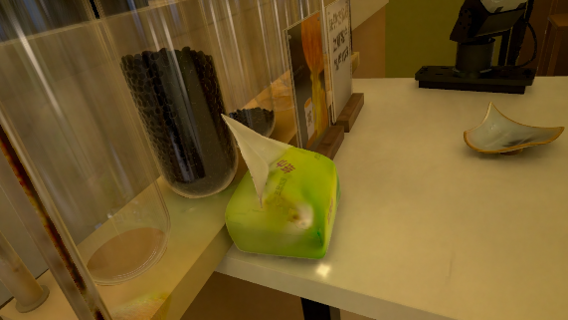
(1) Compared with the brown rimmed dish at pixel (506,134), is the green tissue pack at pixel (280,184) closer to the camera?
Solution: Yes
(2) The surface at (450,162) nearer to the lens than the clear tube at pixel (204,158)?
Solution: No
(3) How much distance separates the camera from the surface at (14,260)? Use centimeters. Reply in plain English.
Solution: Approximately 28.9 cm.
